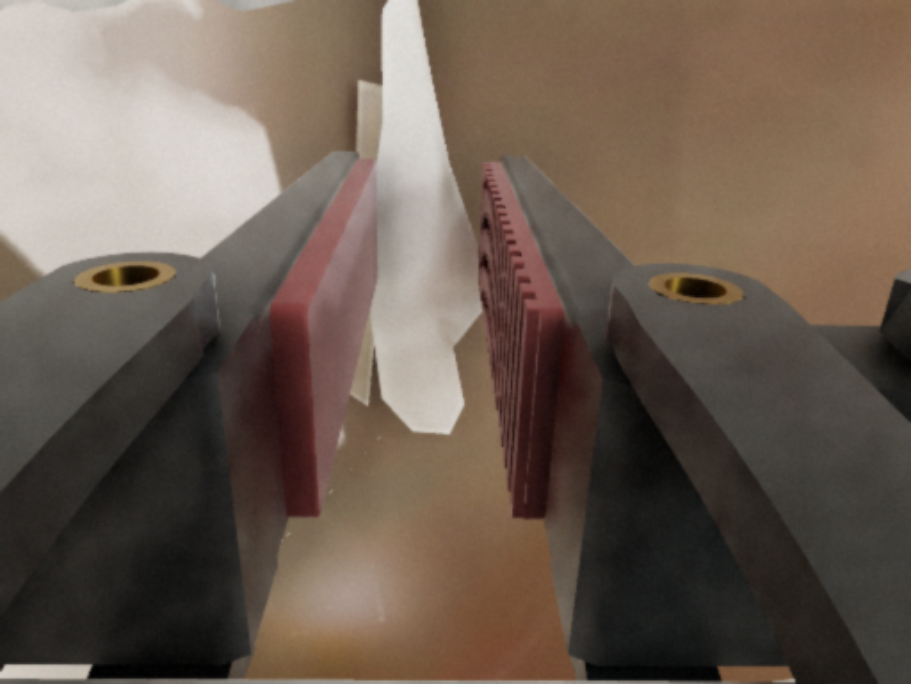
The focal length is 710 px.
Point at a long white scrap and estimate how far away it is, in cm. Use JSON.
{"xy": [415, 189], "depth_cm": 12.2}
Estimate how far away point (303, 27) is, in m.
0.146
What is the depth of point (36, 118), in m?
0.151
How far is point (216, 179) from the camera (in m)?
0.157
